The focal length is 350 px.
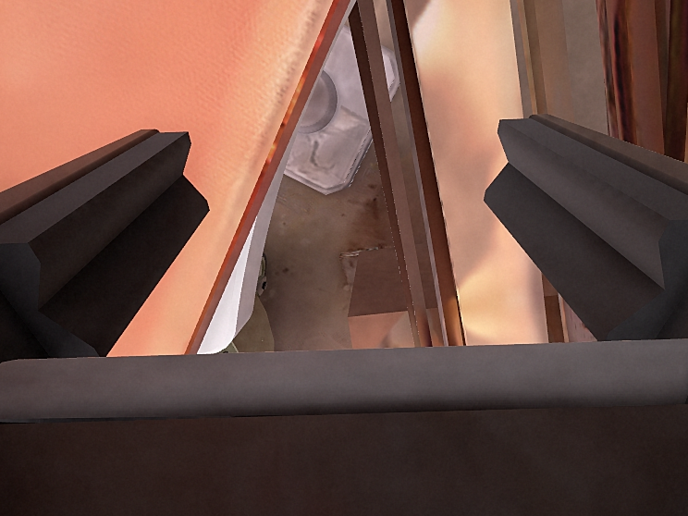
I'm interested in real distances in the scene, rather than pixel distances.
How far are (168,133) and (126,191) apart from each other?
1.22 inches

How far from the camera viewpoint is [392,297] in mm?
432

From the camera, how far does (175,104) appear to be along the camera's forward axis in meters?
0.131

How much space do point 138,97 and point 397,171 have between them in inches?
8.41

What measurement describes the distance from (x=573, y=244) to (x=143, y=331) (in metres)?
0.168

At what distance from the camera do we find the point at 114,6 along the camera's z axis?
0.124 meters

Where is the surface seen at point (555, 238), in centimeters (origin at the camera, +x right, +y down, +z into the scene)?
(4.1, -0.4, 6.8)

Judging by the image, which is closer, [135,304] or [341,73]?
[135,304]

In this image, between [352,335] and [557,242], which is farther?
[352,335]

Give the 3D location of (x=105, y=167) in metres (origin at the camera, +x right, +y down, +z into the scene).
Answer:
(-0.044, -0.017, 0.065)

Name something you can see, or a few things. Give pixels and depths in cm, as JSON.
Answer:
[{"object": "thin wood strip", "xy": [360, 37], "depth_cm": 27.9}]

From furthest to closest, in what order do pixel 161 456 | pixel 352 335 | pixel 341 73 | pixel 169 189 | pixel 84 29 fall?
pixel 341 73
pixel 352 335
pixel 84 29
pixel 169 189
pixel 161 456

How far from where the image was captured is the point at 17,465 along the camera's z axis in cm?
1.9

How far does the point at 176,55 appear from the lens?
0.126 metres

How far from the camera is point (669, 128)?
0.164 m

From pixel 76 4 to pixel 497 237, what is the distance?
11.15 inches

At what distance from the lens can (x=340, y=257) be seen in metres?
0.856

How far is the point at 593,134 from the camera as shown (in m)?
0.069
